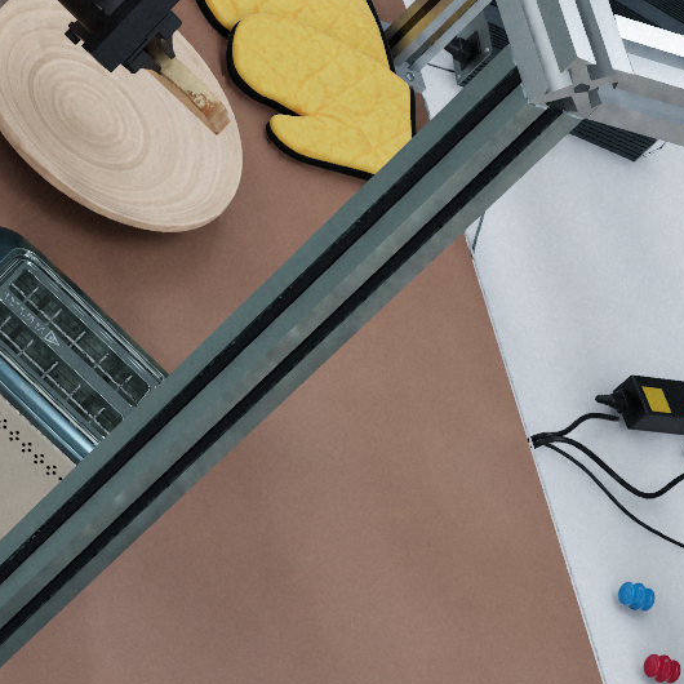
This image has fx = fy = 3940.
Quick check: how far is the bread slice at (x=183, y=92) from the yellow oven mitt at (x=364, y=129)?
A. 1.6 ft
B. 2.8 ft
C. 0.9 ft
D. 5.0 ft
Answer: A
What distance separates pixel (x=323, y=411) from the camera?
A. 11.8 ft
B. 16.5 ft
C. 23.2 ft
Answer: A
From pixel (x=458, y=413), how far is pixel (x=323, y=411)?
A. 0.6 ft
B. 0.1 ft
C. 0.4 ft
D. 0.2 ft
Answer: A
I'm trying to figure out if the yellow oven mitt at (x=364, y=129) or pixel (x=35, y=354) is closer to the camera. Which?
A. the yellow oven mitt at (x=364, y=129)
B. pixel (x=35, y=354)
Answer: B
